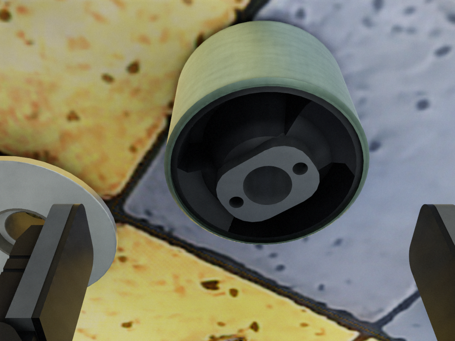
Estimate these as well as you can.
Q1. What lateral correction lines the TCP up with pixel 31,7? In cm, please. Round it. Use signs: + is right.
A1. -7

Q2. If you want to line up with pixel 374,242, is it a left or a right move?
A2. right

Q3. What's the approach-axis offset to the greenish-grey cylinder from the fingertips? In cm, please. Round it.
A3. 3

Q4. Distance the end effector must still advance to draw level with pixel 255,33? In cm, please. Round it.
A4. 5

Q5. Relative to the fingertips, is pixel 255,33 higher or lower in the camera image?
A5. higher

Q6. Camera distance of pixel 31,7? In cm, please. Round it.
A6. 18

